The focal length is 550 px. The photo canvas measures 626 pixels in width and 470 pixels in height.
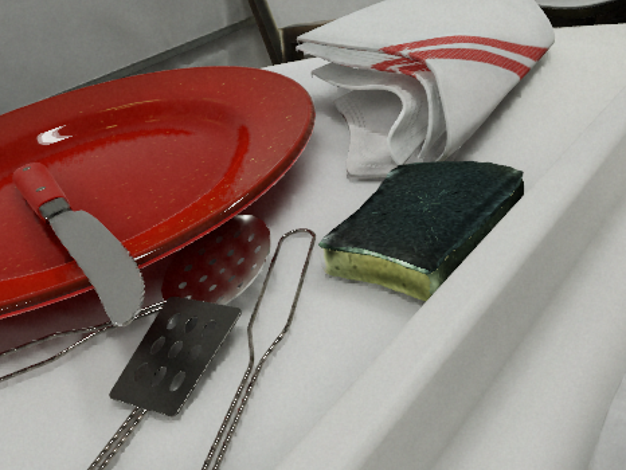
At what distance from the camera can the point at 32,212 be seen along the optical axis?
0.910ft

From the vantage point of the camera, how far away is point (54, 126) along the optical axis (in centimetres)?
36.0

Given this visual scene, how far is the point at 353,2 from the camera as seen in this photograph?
1.434 metres

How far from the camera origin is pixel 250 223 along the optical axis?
0.208m

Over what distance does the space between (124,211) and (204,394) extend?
0.129 m

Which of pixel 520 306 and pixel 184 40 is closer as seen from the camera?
pixel 520 306

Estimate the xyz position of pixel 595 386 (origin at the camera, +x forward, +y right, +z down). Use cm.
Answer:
(13.3, 6.7, 3.6)

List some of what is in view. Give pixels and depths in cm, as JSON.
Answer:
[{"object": "white cloth", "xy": [394, 106], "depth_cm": 30.7}, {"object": "red handled knife", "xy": [110, 288], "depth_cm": 16.8}, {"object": "slotted metal spatula", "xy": [132, 388], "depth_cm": 16.3}]

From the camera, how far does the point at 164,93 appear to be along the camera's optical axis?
0.366m

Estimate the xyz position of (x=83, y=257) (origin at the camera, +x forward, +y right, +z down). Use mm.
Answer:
(192, -80, 8)

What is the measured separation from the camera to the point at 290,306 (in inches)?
7.32

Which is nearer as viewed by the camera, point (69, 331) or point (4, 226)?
point (69, 331)

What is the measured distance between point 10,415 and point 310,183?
149 mm

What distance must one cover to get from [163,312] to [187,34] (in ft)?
4.067

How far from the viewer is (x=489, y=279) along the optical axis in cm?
13.3

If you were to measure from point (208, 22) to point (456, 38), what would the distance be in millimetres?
1180

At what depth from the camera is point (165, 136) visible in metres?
0.335

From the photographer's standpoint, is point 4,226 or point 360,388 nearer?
point 360,388
